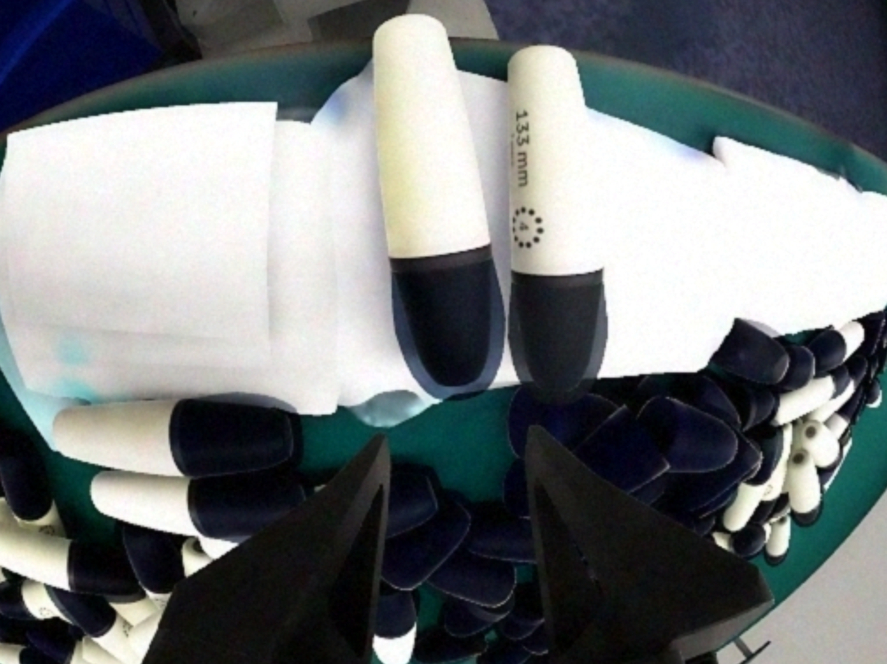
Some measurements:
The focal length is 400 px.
wrist-cam end effector alignment to pixel 735,173 (mm; count left and down as positive): -165, -77
wrist-cam end effector alignment to pixel 223,151 (mm; count left and down as positive): 88, -83
distance, fingertips to pixel 394,415 (mm): 74
